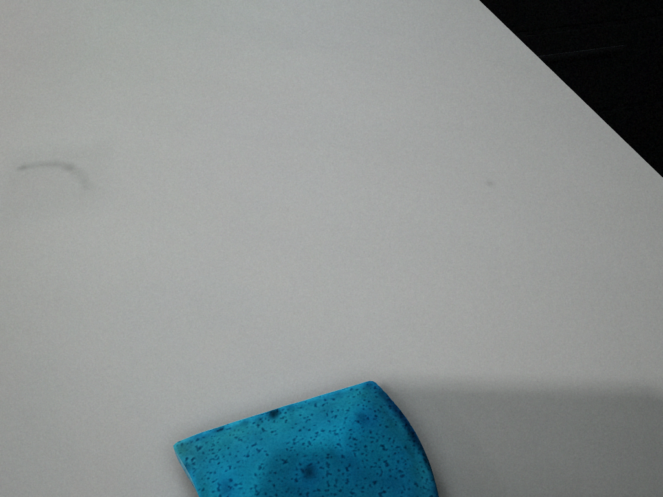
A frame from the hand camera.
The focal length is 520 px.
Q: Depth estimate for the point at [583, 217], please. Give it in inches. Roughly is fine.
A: 10 in
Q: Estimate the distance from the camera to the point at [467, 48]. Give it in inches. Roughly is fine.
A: 13 in
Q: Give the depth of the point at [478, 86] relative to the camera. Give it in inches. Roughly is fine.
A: 12 in
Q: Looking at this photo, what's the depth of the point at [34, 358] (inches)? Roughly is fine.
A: 8 in
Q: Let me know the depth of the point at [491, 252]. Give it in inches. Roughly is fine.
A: 9 in
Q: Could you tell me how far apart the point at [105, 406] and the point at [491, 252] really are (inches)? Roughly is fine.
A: 6 in
